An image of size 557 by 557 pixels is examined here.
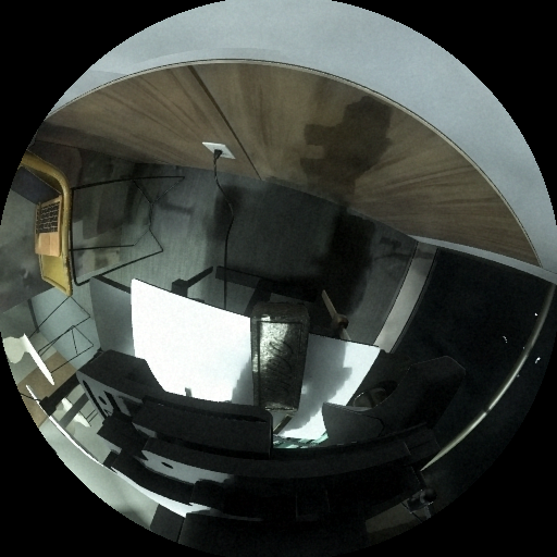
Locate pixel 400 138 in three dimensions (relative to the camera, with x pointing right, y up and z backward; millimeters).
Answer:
(192, 220, -208)

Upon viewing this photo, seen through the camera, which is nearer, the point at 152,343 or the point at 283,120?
the point at 152,343

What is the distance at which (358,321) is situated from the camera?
1205mm

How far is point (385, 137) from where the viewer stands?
22.7 centimetres

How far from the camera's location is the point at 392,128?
7.68 inches

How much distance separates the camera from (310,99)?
198mm

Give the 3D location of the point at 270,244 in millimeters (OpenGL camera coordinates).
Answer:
(-46, 192, -1084)

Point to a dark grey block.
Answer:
(281,390)

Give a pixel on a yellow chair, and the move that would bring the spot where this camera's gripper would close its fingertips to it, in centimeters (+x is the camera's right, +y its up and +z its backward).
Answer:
[61,269], offset (-76.3, 13.5, -24.5)

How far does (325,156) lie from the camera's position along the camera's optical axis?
0.409 meters

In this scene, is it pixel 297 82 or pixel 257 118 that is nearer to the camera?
pixel 297 82

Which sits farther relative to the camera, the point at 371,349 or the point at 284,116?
the point at 284,116

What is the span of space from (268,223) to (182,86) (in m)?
0.875

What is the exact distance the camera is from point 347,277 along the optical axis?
1.124m

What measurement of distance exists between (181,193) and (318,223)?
0.841 metres

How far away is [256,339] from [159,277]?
1282mm

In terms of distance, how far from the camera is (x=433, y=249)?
1042 mm

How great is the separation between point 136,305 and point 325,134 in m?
0.420

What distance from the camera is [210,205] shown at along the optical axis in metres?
1.028
